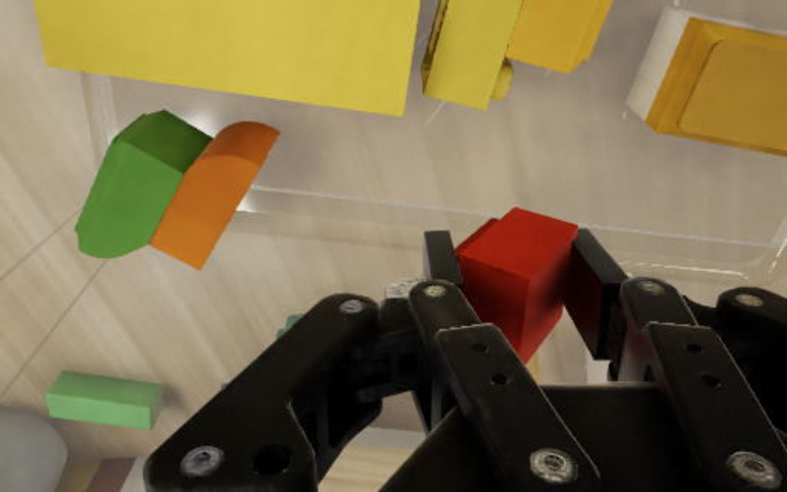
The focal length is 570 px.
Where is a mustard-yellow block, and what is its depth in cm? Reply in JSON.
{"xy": [710, 66], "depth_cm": 15.6}
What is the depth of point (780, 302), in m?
0.12
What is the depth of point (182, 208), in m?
0.18
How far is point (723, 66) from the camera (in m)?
0.16
